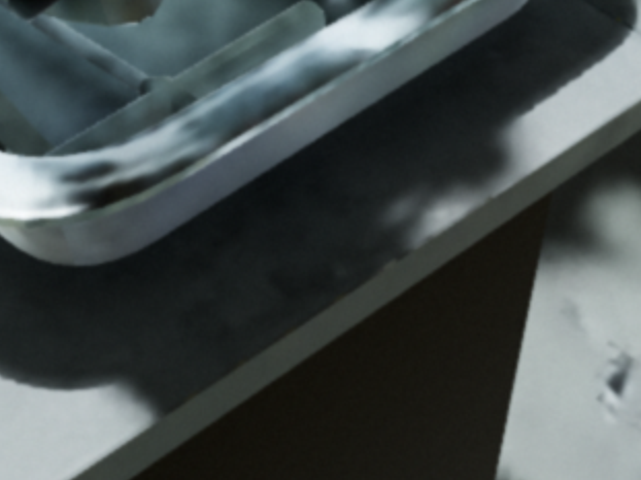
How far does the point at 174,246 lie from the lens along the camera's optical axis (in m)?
0.26

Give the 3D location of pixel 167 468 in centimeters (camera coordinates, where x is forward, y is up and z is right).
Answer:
(30.2, -5.3, -3.5)

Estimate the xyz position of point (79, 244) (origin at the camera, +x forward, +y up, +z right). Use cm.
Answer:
(24.5, -0.1, -4.5)

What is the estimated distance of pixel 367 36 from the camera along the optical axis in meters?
0.24

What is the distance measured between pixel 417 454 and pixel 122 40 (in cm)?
16.8

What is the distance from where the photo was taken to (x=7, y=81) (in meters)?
0.29

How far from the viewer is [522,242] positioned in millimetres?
364

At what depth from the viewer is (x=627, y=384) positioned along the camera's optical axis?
2.039 feet

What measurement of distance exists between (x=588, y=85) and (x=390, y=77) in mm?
52

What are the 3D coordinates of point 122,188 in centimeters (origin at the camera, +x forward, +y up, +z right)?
(21.2, 0.8, -3.2)

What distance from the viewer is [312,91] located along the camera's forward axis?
0.758 ft

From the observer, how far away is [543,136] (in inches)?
11.34

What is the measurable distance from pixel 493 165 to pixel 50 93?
0.10 m

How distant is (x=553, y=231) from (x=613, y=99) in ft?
1.31

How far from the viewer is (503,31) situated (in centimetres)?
31.4

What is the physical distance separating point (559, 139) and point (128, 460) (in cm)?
12.0

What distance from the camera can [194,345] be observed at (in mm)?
247
